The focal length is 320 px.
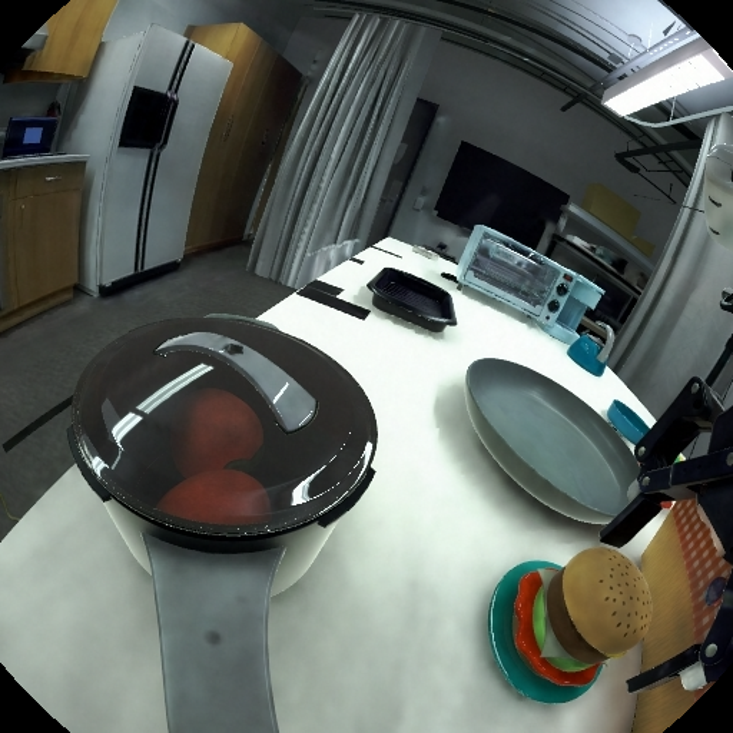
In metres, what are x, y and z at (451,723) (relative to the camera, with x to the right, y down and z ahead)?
(0.038, 0.161, 0.078)

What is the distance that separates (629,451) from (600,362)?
48.5cm

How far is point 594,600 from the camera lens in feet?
0.30

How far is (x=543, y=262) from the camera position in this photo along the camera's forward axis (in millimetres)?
764

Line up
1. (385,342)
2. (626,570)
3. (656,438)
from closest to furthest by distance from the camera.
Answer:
(626,570) → (656,438) → (385,342)

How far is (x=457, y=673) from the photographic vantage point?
10.3 centimetres

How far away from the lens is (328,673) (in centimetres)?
9.3

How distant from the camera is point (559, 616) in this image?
10.3 cm

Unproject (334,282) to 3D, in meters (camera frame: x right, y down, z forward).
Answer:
(-0.055, -0.143, 0.541)

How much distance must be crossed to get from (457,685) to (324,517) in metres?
0.12

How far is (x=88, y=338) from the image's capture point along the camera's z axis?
1.20 metres

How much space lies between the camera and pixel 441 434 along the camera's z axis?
0.27 meters

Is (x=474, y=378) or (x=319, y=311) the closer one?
(x=474, y=378)

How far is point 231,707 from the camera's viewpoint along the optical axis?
3.5 cm

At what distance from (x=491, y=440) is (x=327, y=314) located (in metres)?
0.26

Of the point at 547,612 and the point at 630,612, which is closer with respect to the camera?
the point at 630,612

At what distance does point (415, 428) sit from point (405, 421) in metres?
0.01
